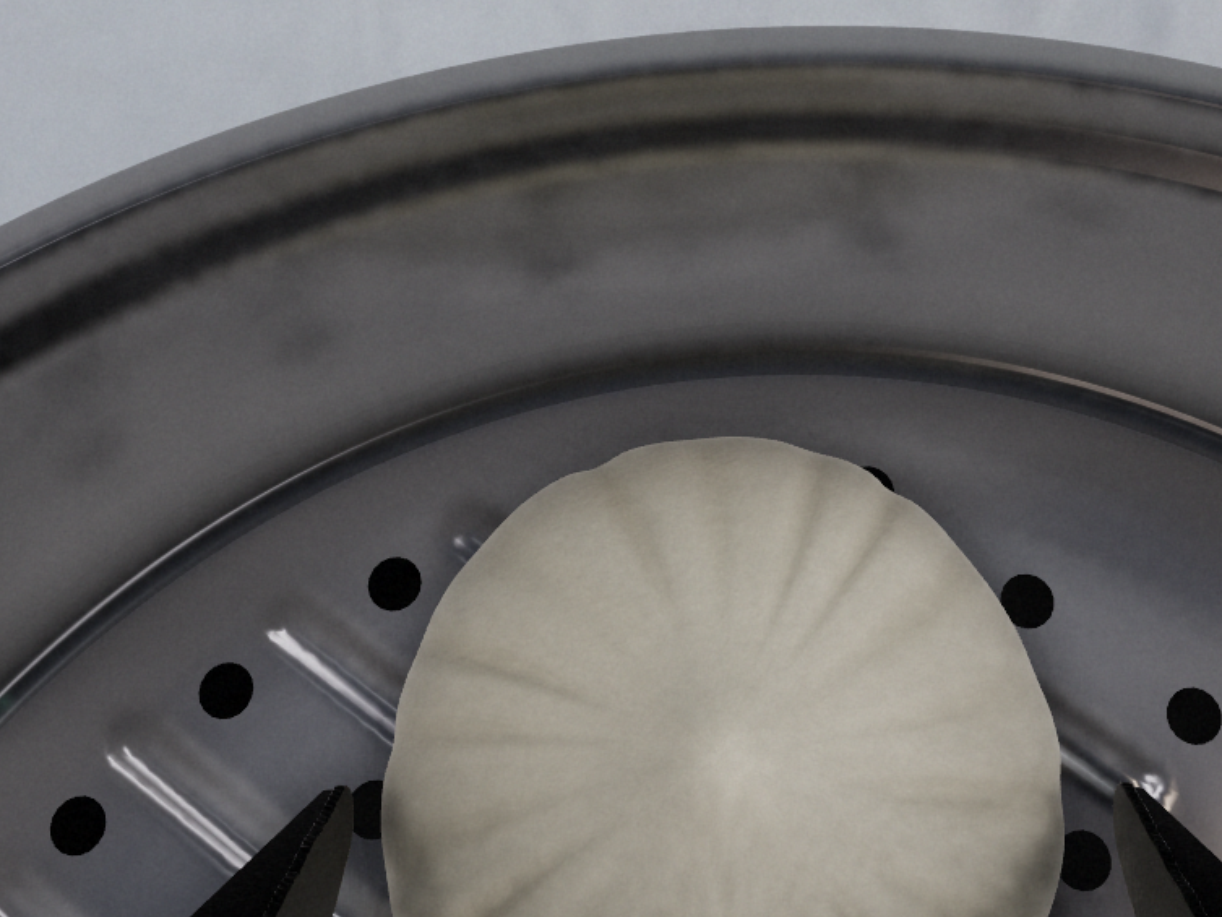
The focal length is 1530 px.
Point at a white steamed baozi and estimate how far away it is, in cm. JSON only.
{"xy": [826, 857], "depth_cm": 14.4}
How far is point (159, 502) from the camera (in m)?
0.189
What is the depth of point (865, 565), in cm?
16.1
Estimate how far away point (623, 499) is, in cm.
16.8
